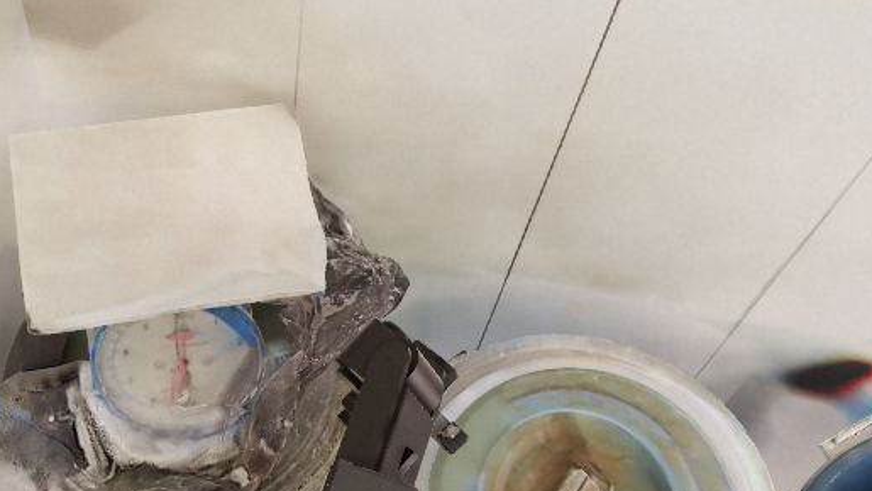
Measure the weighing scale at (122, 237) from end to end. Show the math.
Actual size ≈ 31.7 cm
Edges: (22, 286), (326, 250)
Size in pixels = √((326 − 22)² + (286 − 250)²) = 306 px
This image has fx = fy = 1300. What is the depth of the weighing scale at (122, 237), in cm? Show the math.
Depth = focal length × actual size ÷ size in pixels = 1300 × 31.7 ÷ 306 = 134.7 cm
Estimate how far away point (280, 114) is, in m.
1.429
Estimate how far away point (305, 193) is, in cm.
139.0
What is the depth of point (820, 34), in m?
1.188
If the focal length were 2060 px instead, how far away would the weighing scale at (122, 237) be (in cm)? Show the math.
Depth = focal length × actual size ÷ size in pixels = 2060 × 31.7 ÷ 306 = 213.4 cm
